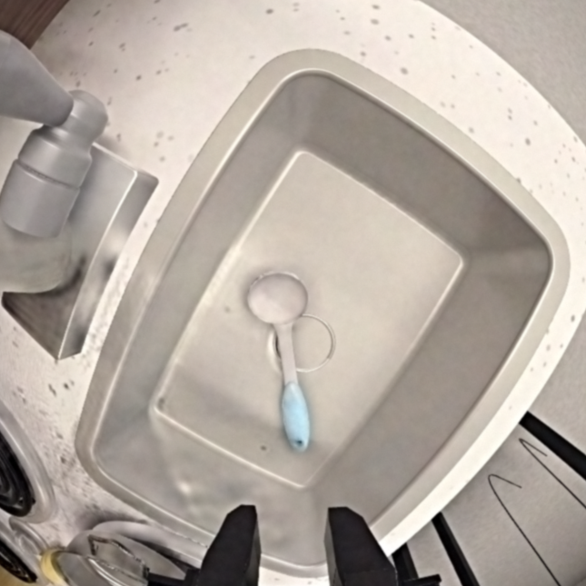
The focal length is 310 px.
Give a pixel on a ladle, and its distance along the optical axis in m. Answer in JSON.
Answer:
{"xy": [285, 302], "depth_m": 0.192}

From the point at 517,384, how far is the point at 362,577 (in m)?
0.124

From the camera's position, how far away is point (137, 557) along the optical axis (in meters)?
0.096

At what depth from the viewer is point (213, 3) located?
108mm

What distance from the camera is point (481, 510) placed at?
829 millimetres

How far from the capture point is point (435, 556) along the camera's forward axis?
861 mm

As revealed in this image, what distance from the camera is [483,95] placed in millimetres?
113

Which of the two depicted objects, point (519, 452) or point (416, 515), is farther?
point (519, 452)

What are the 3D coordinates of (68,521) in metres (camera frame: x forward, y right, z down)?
(0.148, -0.174, 0.173)

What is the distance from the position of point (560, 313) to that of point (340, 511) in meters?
0.150

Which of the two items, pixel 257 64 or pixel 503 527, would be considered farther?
pixel 503 527

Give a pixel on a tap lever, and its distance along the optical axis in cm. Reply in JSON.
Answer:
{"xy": [27, 88], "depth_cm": 4.8}

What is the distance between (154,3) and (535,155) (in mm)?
219

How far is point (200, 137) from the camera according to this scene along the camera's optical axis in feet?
0.387

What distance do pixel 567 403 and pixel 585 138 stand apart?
966mm

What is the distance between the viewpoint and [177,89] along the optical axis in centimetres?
11.5

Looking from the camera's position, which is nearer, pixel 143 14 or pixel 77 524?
pixel 143 14

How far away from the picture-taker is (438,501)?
140 mm

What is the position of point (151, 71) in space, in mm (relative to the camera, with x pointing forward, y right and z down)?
(113, -68, -107)
